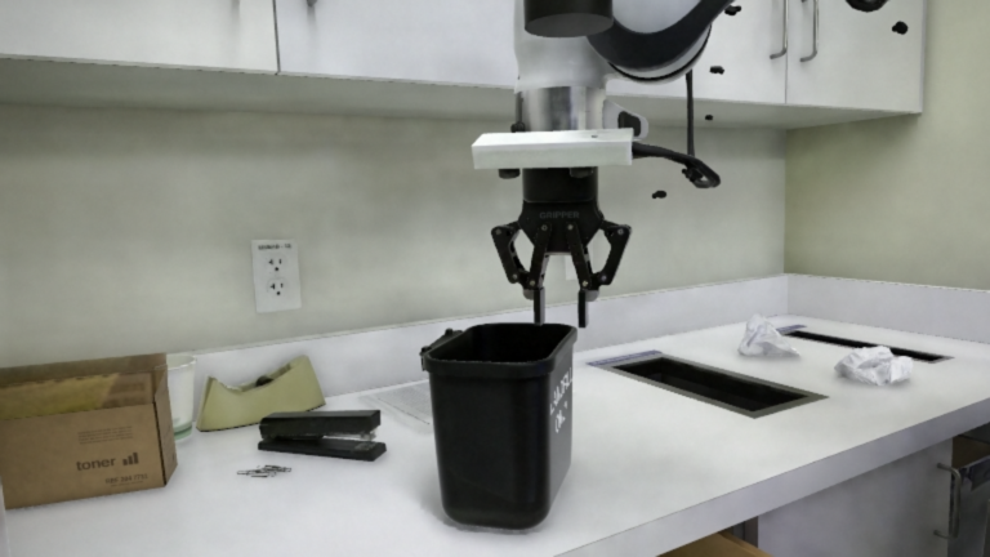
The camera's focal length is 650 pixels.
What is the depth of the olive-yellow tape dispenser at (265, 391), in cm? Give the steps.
Real size ~ 16.9 cm
Edge pixels: (200, 405), (318, 381)
Size in pixels = sqrt((318 - 200)**2 + (405 - 381)**2) = 120 px
Depth = focal length * real size / size in pixels = 650 * 16.9 / 120 = 91.5 cm
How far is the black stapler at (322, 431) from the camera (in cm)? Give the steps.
Real size ~ 5.4 cm
Edge pixels: (322, 411), (322, 456)
Size in pixels = 456 - 411 = 45 px
Depth = focal length * real size / size in pixels = 650 * 5.4 / 45 = 78.0 cm
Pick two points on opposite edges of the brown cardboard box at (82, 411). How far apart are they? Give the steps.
Real size ~ 16.0 cm
Edge pixels: (77, 361), (91, 497)
Size in pixels = sqrt((91 - 77)**2 + (497 - 361)**2) = 137 px
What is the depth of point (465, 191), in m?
1.193
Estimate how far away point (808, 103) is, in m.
1.158
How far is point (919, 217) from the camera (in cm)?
136.4
